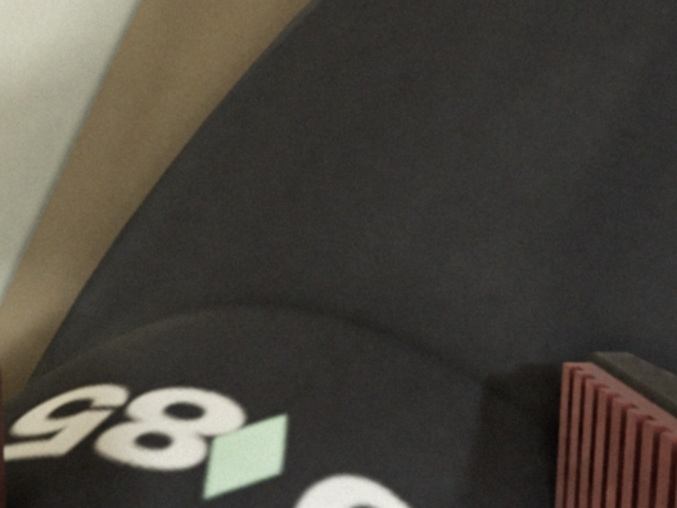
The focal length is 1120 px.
Q: For point (325, 314) and point (240, 439), whose distance to the camera is larger?
A: point (325, 314)
Q: Depth estimate for point (314, 301), please. Give it in centimeters. Roughly is fine.
A: 16 centimetres
Q: Who's closer to the camera, point (610, 463) or point (478, 190)?
A: point (610, 463)
Q: How far into the scene is point (389, 162), counting from the camera (centimeters)? Roughly is fine.
A: 16 centimetres
Q: Find the distance between point (425, 174) and the camera. Give it in centimeters. Roughly is fine.
A: 16 centimetres
